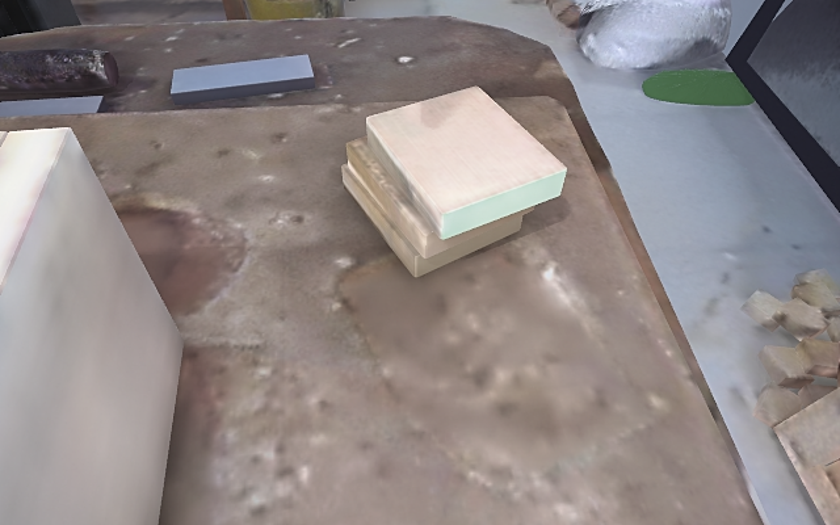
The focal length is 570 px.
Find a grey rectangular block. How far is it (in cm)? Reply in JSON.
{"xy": [286, 76], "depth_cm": 44.6}
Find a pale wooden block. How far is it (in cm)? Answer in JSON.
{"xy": [432, 148], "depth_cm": 28.3}
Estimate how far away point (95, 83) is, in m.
0.434
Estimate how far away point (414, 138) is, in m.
0.288
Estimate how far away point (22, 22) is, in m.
0.624
